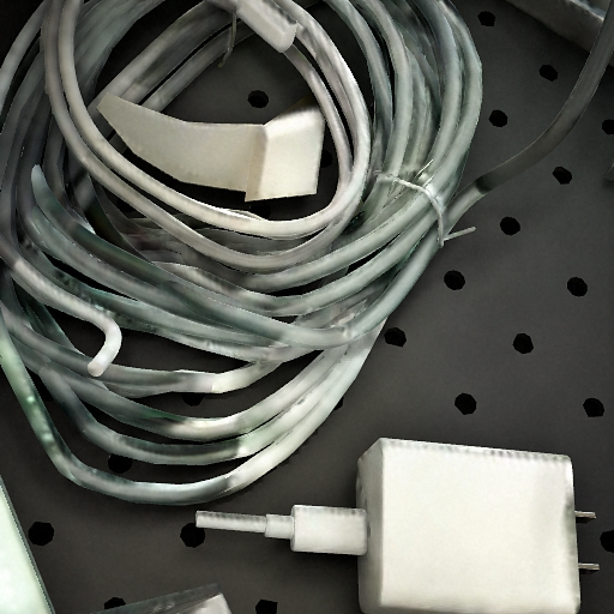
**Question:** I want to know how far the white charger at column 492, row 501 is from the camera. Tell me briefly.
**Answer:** About 288 mm from the camera.

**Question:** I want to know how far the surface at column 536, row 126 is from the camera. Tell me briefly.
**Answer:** About 364 mm from the camera.

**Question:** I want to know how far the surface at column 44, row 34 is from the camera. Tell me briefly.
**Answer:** About 328 mm from the camera.

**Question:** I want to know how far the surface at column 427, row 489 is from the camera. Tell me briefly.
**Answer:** About 286 mm from the camera.

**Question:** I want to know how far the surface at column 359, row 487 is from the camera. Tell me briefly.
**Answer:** About 303 mm from the camera.

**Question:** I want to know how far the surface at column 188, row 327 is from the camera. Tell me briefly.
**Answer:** About 304 mm from the camera.

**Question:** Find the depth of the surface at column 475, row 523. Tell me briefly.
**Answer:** About 285 mm.

